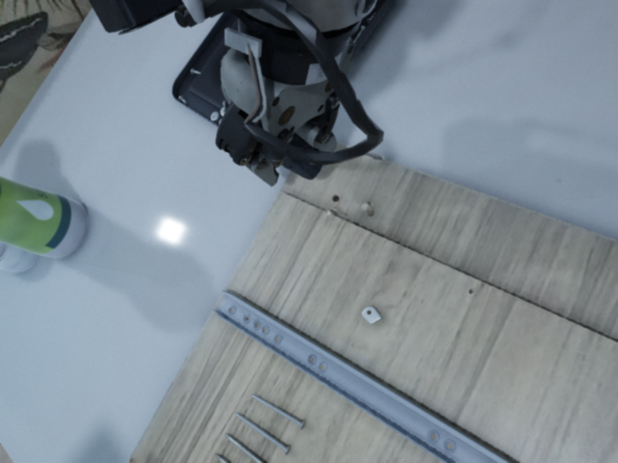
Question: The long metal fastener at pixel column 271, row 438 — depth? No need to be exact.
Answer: 32 centimeters

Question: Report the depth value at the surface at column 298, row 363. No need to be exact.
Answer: 33 centimeters

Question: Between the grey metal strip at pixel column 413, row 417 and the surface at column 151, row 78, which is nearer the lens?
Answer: The grey metal strip at pixel column 413, row 417

